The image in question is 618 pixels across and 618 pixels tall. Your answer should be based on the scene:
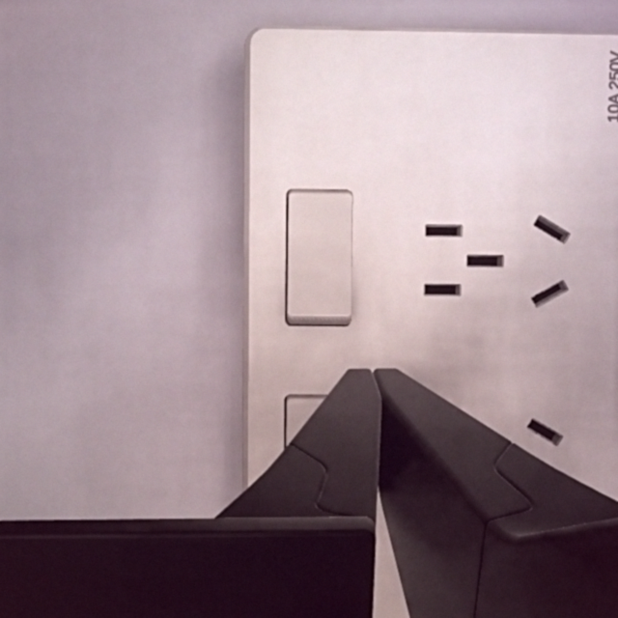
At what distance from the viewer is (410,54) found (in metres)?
0.134

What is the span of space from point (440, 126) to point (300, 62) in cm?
3.3

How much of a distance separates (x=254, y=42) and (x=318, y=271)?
50mm

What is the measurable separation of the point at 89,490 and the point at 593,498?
0.450ft

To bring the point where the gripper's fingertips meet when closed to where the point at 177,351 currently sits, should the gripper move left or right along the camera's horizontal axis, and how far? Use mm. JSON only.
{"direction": "left", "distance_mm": 44}

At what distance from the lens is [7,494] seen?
6.47 inches

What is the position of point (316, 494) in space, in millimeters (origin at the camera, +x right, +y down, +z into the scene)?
(1, 18, 62)

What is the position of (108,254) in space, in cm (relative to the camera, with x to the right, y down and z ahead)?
(-5.1, -1.4, 16.1)

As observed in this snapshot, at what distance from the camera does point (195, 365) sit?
163mm

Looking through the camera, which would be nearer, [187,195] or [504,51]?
[504,51]

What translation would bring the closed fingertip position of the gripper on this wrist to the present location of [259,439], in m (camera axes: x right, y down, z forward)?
(-0.021, 0.013, 0.029)

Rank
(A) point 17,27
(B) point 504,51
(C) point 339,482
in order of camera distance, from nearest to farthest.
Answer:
(C) point 339,482 < (B) point 504,51 < (A) point 17,27

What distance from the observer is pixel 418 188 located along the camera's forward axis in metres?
0.135

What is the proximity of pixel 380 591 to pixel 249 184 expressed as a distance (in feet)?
0.309

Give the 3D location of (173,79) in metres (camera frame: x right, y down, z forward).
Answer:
(-0.034, -0.058, 0.159)

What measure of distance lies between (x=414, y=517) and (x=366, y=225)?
7.1cm

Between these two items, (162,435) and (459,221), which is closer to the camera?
(459,221)

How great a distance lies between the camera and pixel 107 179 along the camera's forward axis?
0.525ft

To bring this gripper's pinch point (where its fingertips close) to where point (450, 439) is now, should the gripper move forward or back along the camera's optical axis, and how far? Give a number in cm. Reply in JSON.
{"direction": "back", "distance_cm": 3.4}

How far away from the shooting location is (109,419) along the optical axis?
16.4 centimetres

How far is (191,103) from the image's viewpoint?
159 millimetres

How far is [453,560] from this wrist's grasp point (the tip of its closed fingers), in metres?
0.045

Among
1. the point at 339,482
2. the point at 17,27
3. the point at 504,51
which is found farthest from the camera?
the point at 17,27

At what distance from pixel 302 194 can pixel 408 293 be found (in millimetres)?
31

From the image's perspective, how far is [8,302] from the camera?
0.529 ft

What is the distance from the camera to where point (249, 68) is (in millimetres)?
133

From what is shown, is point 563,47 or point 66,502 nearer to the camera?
point 563,47
